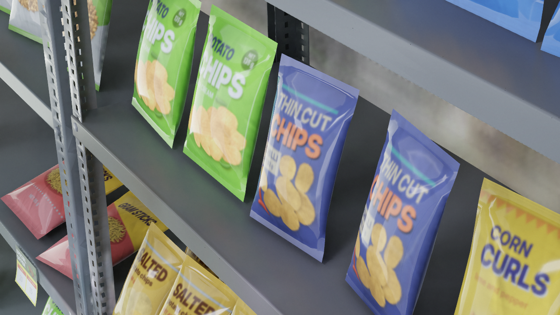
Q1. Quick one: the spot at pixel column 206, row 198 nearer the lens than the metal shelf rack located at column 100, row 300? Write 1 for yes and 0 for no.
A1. 1

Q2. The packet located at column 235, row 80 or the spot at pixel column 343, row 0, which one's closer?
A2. The spot at pixel column 343, row 0, by the look of it.

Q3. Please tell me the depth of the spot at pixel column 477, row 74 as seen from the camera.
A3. It's about 0.88 metres away.

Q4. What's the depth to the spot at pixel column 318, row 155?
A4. The depth is 1.33 metres.

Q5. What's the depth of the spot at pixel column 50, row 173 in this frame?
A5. I'd say 2.27 metres.

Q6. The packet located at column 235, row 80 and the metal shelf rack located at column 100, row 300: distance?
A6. roughly 0.58 metres

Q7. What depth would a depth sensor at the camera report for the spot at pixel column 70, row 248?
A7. The camera is 1.88 metres from the spot at pixel column 70, row 248.

